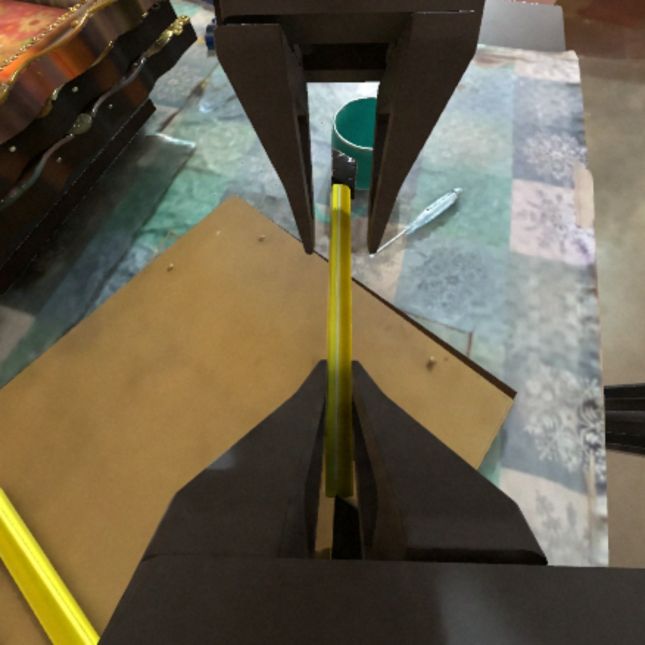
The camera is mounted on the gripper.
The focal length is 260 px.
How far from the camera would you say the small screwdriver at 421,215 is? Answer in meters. 0.240 m
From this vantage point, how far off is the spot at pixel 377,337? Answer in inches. 7.8 in
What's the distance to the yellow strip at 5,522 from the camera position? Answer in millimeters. 173 mm
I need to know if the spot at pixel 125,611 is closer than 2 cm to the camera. no
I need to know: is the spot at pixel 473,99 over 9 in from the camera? yes
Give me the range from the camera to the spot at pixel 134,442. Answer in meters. 0.189 m
